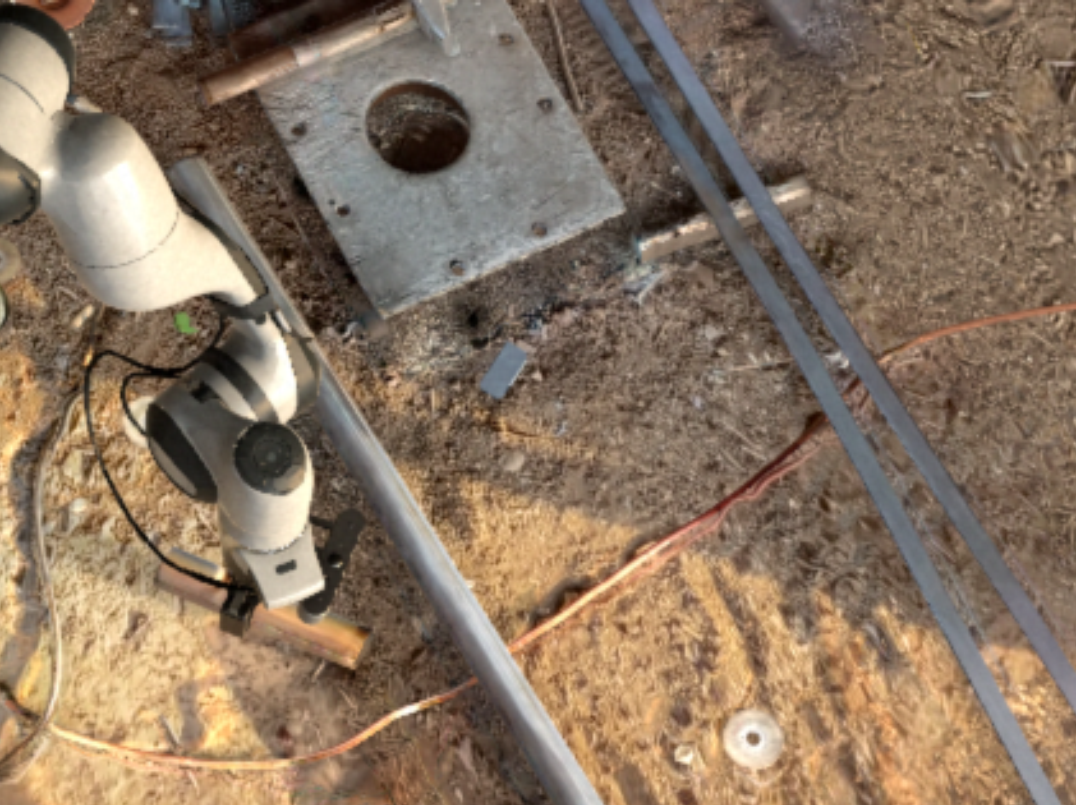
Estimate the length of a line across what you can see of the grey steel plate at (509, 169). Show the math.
Physical size ≈ 30.3 cm
Edges: (317, 208), (559, 93)
Size in pixels = √((559 − 317)² + (208 − 93)²) = 268 px
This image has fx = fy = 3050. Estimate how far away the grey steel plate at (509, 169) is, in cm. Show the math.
Distance from the camera = focal length × physical size / size in pixels = 3050 × 30.3 / 268 = 344.8 cm
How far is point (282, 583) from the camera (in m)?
2.971
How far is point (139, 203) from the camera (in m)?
2.658
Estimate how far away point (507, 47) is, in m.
3.370
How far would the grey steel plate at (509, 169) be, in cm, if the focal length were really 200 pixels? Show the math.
Distance from the camera = focal length × physical size / size in pixels = 200 × 30.3 / 268 = 22.6 cm
